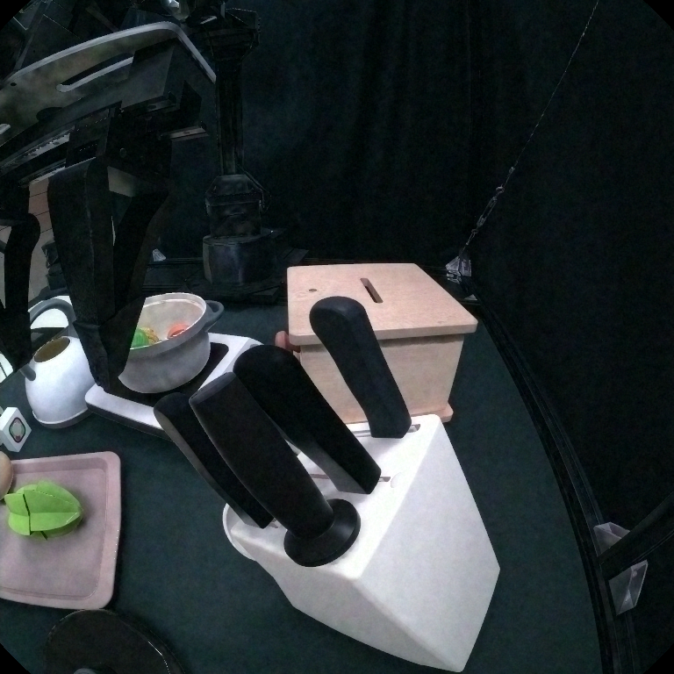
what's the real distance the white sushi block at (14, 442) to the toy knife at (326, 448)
377mm.
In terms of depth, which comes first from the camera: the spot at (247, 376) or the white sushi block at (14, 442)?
The spot at (247, 376).
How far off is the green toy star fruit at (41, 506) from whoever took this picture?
134mm.
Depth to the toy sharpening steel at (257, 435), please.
65mm.
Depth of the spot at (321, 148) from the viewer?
575mm.
